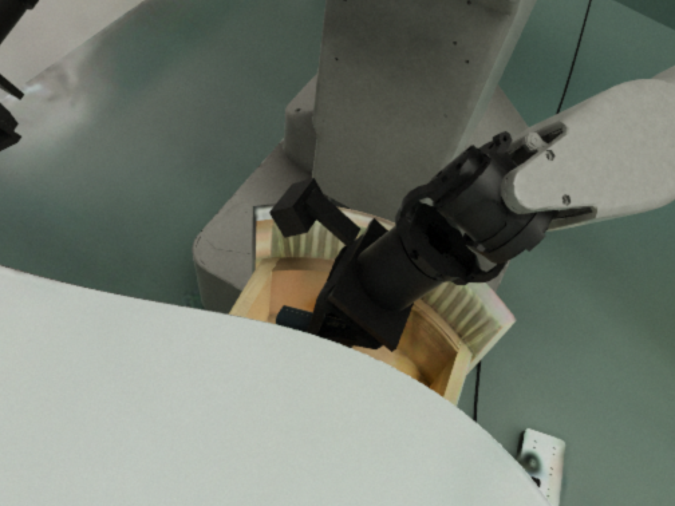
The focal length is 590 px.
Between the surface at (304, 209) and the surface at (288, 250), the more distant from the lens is the surface at (288, 250).
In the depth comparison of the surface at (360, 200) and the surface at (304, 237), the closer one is the surface at (304, 237).
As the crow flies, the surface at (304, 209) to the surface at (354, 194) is 0.374 metres.
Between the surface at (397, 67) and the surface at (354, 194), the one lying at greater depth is the surface at (354, 194).
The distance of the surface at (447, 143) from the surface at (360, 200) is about 0.197 metres.
